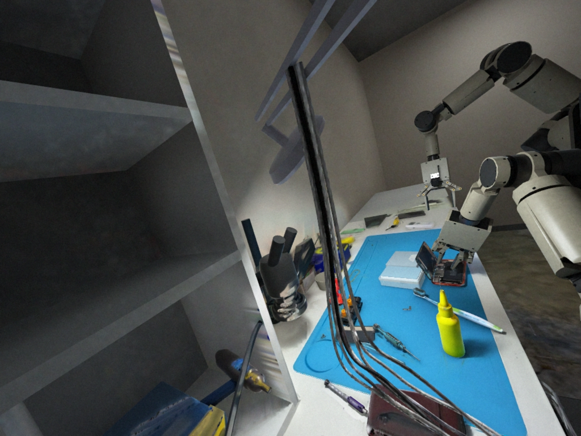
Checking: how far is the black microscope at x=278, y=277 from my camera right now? Approximately 48.2 cm
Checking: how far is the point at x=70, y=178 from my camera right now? Approximately 37.9 cm
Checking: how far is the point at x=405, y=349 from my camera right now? Approximately 42.5 cm
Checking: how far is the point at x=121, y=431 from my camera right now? Approximately 30.7 cm
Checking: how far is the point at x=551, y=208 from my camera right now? Approximately 29.8 cm
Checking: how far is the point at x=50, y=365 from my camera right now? Approximately 16.6 cm
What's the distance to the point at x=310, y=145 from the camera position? Approximately 20.6 cm
